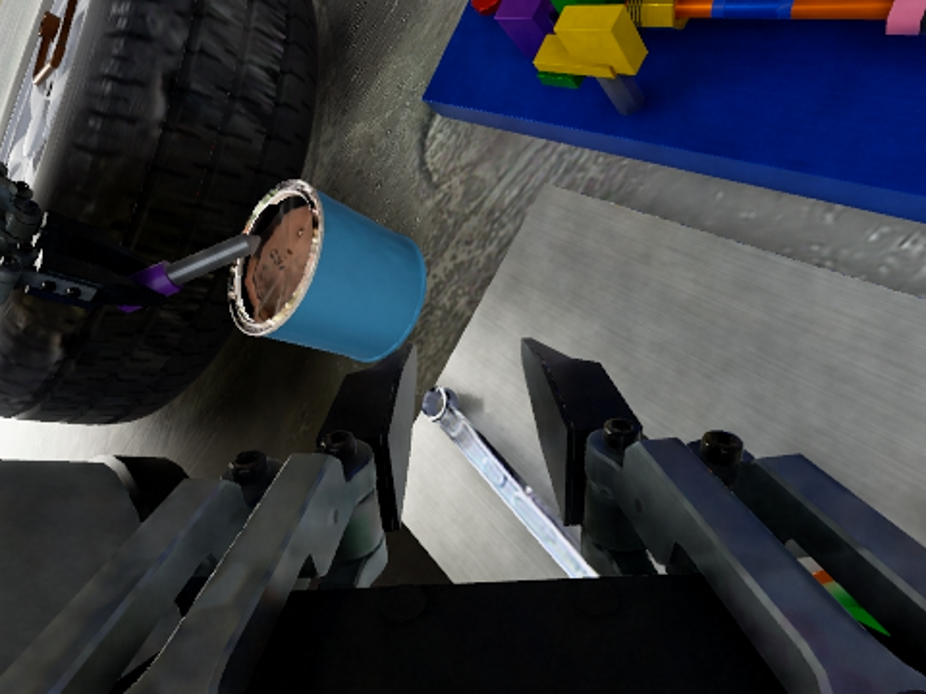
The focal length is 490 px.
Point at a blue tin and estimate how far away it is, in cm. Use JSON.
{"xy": [311, 278], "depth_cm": 26.8}
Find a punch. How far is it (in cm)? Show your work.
Location: (164, 280)
Edge pixels: (147, 285), (260, 240)
Size in pixels = √((260 - 147)² + (285 - 240)²) = 122 px
True size ≈ 6.5 cm
Distance = focal length × true size / size in pixels = 490 × 6.5 / 122 = 26.1 cm
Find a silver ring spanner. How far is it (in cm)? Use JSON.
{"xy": [527, 511], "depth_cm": 21.3}
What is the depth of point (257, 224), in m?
0.327
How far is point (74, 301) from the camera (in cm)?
24.4
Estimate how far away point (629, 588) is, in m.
0.050
